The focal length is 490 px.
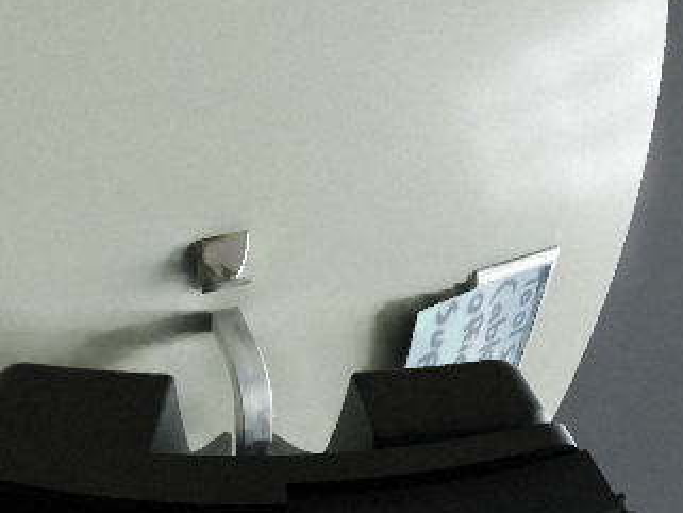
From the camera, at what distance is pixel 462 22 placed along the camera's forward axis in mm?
131

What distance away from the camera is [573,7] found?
0.495ft

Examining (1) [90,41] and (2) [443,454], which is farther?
(1) [90,41]

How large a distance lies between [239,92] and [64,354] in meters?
0.086

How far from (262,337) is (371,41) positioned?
0.299 ft

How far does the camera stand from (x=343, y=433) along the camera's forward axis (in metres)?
0.055

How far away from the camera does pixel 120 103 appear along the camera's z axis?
0.098m

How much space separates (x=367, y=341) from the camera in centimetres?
17.2

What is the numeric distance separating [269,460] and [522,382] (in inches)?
1.12

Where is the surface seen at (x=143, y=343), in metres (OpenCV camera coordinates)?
(-0.055, 0.026, 0.131)

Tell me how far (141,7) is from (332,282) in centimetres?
9.5

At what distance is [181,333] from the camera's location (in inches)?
5.32

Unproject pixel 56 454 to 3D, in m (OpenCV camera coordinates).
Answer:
(-0.022, 0.018, 0.034)

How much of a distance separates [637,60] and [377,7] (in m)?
0.143

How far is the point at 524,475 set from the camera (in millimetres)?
40

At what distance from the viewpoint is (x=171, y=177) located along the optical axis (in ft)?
0.368

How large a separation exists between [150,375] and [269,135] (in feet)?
0.276

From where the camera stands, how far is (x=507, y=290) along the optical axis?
195 millimetres

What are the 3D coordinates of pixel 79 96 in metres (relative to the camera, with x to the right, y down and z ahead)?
(-0.057, -0.034, 0.093)
